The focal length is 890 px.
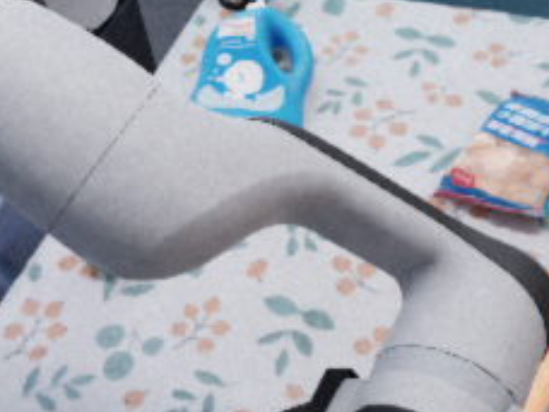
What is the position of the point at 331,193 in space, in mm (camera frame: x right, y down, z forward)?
(35, -7, 552)

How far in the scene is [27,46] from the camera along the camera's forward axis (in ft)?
1.530

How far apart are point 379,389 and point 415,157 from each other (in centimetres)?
52.5

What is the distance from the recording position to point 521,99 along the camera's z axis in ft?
3.436

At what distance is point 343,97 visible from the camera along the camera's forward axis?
1099 mm

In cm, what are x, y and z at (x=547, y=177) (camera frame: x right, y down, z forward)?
(28.2, -2.8, 94.4)

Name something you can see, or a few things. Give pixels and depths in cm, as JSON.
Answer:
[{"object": "blue snack bag", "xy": [487, 174], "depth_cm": 95.9}]

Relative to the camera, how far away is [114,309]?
3.039 ft

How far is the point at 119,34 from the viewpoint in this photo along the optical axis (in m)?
1.274

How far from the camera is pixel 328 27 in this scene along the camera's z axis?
1187mm

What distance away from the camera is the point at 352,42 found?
1165mm

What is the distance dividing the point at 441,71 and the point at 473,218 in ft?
0.770

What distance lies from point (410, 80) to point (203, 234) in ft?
2.203

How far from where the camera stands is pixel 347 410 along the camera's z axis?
614 mm

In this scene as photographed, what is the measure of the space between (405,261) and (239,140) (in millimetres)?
149
